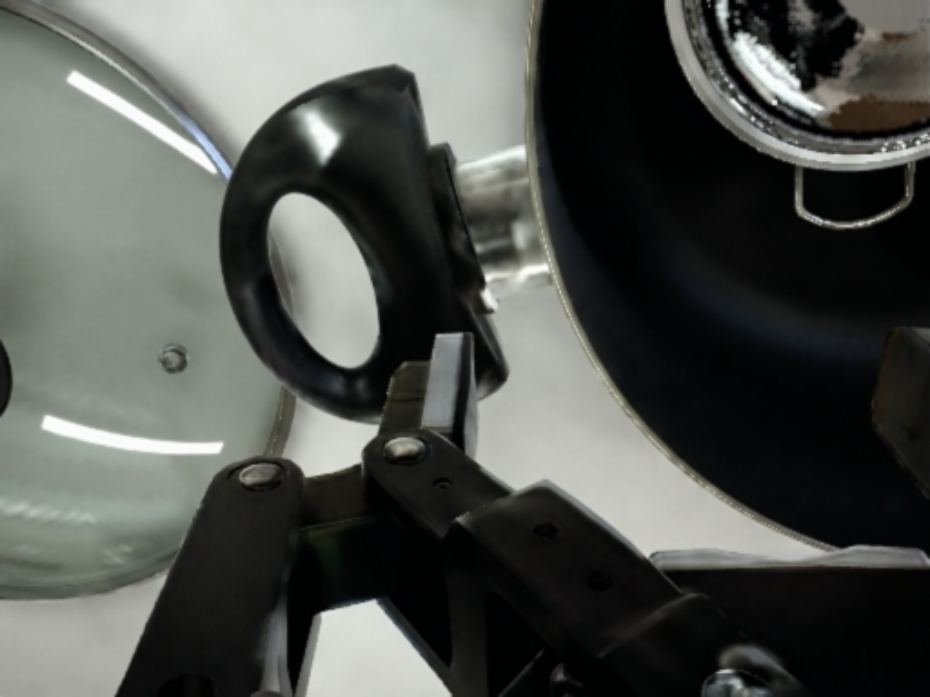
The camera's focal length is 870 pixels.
The gripper should point straight at the pot at <711, 97>. How far must it move in each in-plane direction? Round it. Reply in plain English. 2 cm to the right and 4 cm up should do it.
how much left or right till im lined up with the spot at pixel <266, 149>
Round it. Reply in plain English. For the spot at pixel <266, 149>: 8 cm to the left.
Is the spot at pixel <742, 427> to the gripper's left or to its right? Reply in plain English. Hmm, right.
Looking down the gripper's axis, how far ahead of the tips is the pot at <711, 97>? Round it. Reply in plain English. The pot at <711, 97> is 6 cm ahead.
the spot at pixel <709, 182> relative to the jaws, all three axes please
Round it. Reply in plain English. The fingertips need to go 4 cm to the right, 0 cm up and 13 cm forward.
How far ahead of the fingertips is the spot at pixel <266, 149>, measured along the gripper's pointing direction? Round it. Reply in plain English. Roughly 3 cm ahead of the tips.
